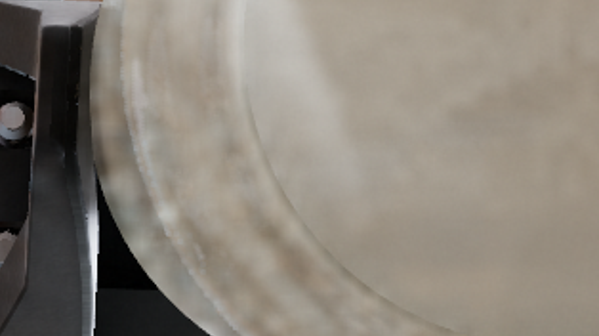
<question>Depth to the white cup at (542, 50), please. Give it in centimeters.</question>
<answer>About 8.8 cm.</answer>
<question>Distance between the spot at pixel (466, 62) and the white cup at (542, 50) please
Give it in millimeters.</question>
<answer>Roughly 5 mm.</answer>
